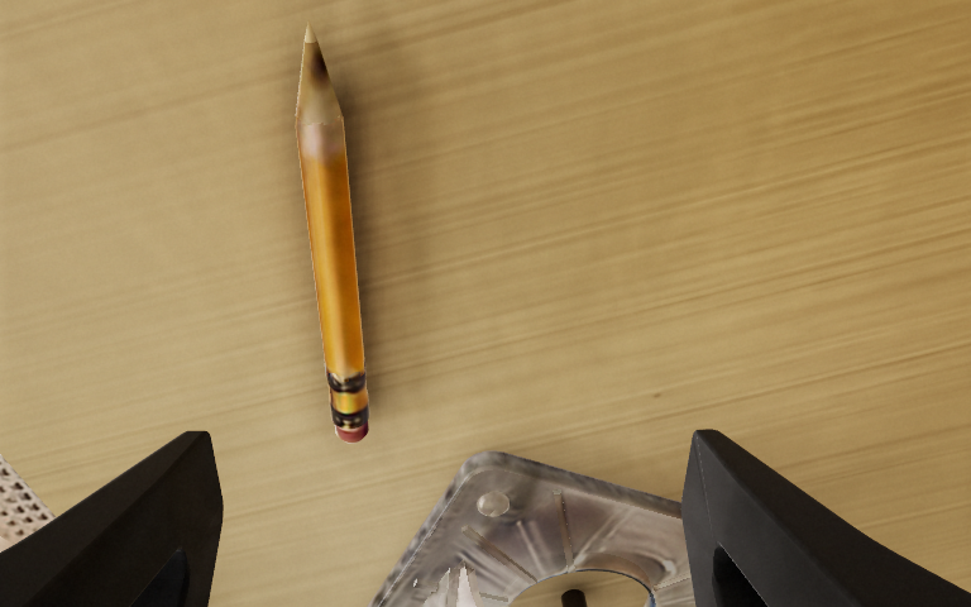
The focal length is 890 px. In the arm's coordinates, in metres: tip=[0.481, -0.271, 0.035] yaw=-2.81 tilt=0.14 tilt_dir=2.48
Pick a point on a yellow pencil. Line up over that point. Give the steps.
Yellow pencil: at (328, 182)
Where the gripper would land: (434, 248)
Offset right in the picture ≈ -0.017 m
Offset up in the picture ≈ 0.019 m
Picture right, in the arm's axes = (cos(yaw), sin(yaw)) = (cos(-2.81), sin(-2.81)) = (-0.946, -0.326)
Picture up, in the arm's axes = (-sin(yaw), cos(yaw)) = (0.326, -0.946)
Move = offset right · picture right + offset up · picture up = -0.017 · (-0.946, -0.326) + 0.019 · (0.326, -0.946) = (0.022, -0.012) m
New position = tip + move = (0.481, -0.271) + (0.022, -0.012) = (0.503, -0.283) m
Length of the move = √(0.022² + (-0.012)²) = 0.025 m
Lined up already (within 0.02 m)? 0.025 ≥ 0.02, so no
